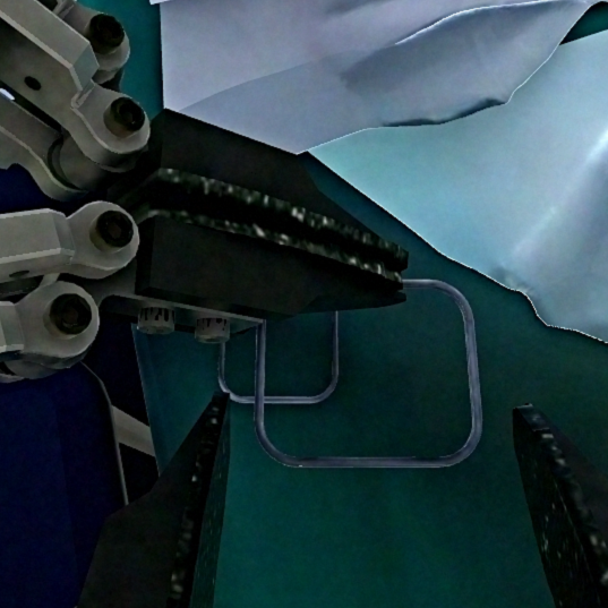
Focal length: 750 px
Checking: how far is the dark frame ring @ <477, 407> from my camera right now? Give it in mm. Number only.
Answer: 145
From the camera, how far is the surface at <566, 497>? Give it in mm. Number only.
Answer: 109
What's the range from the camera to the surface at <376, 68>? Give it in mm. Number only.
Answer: 240
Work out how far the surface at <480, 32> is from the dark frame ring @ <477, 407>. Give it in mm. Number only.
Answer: 150
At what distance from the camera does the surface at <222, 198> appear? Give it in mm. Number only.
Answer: 115
